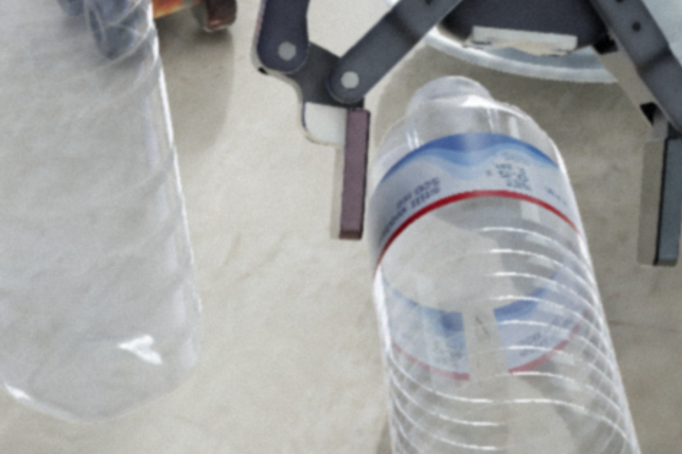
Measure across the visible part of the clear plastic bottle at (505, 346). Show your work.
Actual size ≈ 6.1 cm
Edge pixels: (382, 361), (609, 335)
Size in pixels = √((609 − 382)² + (361 − 335)²) = 228 px
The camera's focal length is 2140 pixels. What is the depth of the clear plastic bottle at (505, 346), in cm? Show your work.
Distance from the camera = focal length × actual size ÷ size in pixels = 2140 × 6.1 ÷ 228 = 57.3 cm
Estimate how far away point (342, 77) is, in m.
0.594
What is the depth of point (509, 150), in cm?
61.5
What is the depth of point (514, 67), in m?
0.733
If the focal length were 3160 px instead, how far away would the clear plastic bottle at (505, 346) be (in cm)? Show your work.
Distance from the camera = focal length × actual size ÷ size in pixels = 3160 × 6.1 ÷ 228 = 84.5 cm
